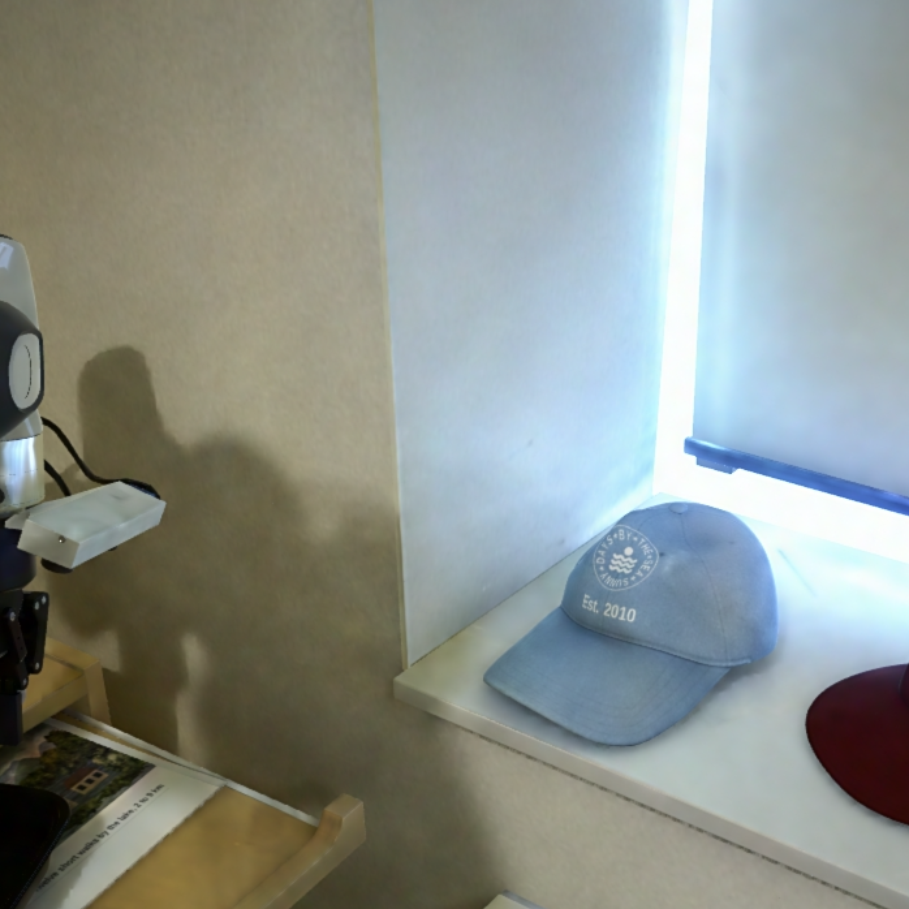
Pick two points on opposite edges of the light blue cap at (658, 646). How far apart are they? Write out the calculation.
Actual size ≈ 13.9 cm
Endpoints: (576, 564), (706, 693)
Size in pixels = √((706 − 576)² + (693 − 564)²) = 183 px
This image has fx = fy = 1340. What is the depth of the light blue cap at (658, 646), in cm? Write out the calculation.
Depth = focal length × actual size ÷ size in pixels = 1340 × 13.9 ÷ 183 = 101.8 cm
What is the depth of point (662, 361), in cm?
122.5
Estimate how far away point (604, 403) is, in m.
1.155
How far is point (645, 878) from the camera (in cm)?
94.2
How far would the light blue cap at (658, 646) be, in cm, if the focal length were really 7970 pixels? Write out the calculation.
Depth = focal length × actual size ÷ size in pixels = 7970 × 13.9 ÷ 183 = 605.4 cm
